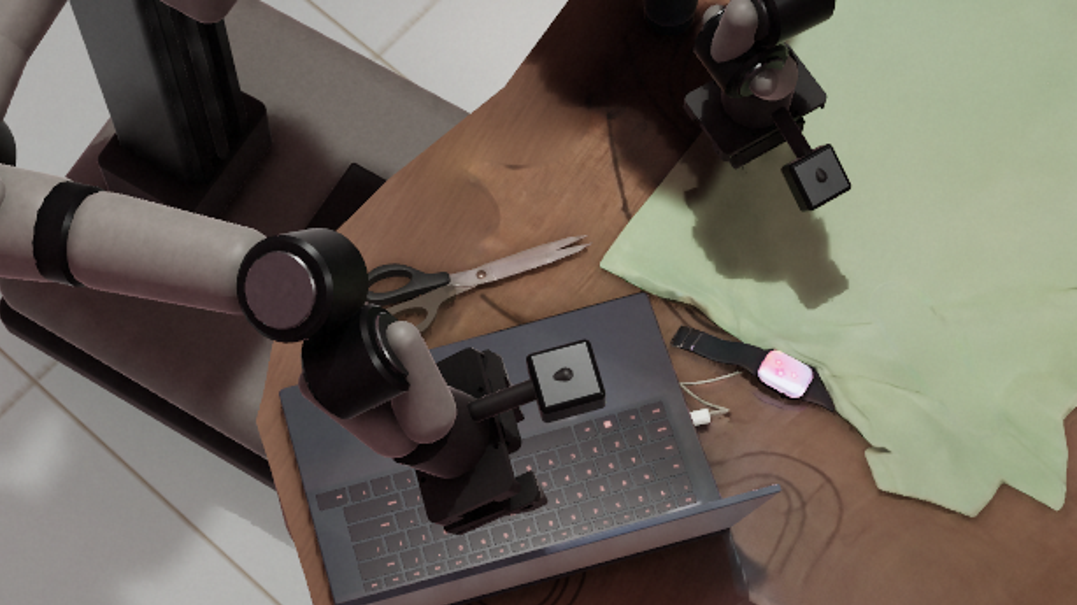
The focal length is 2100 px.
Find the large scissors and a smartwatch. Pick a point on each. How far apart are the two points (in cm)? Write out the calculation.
Large scissors: pixel (441, 283), depth ≈ 180.1 cm
Smartwatch: pixel (809, 388), depth ≈ 175.1 cm
Gap across the image ≈ 32.1 cm
Depth gap = 180.1 - 175.1 = 5.0 cm
Straight-line distance = √(gap across the image² + depth gap²) = √(32.1² + 5.0²) = 32.5 cm
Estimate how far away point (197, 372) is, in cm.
231.0
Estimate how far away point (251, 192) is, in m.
2.379
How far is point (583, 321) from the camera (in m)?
1.772
